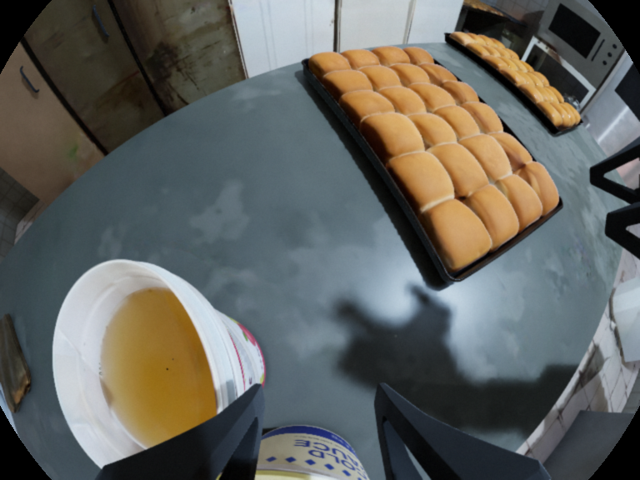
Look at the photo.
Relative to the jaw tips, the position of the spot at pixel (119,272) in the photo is higher.
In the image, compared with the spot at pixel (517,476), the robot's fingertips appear higher.
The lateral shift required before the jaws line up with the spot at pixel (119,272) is 0.161 m to the left.
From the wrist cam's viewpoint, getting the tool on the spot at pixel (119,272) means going up.
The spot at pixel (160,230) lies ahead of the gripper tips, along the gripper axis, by 0.277 m.
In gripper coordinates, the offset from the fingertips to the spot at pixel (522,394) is 0.322 m to the right, 0.201 m down and 0.112 m forward.
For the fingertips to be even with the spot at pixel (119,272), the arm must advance 0.070 m.
